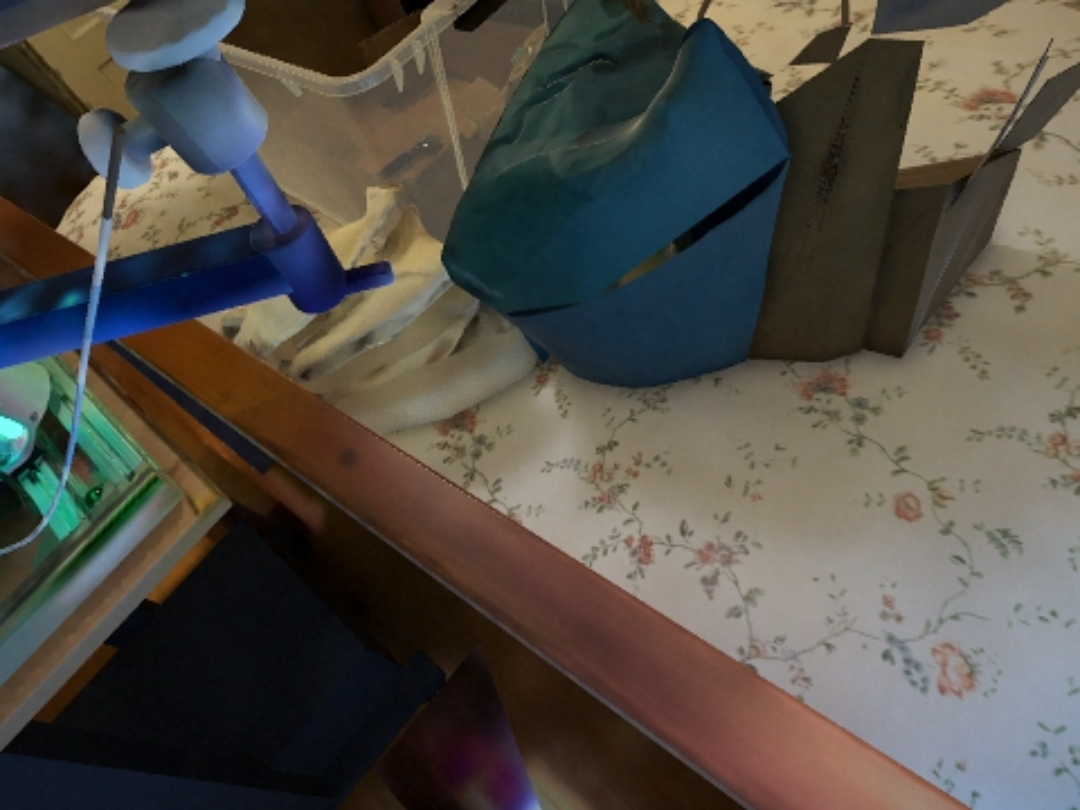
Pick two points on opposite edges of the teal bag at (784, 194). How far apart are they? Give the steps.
Physical size ≈ 40.9 cm
Endpoints: (461, 194), (1007, 194)
Size in pixels = 1007 - 461 = 546 px
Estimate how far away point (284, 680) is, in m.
1.22
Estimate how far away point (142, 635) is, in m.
1.35
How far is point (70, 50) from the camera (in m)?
2.15
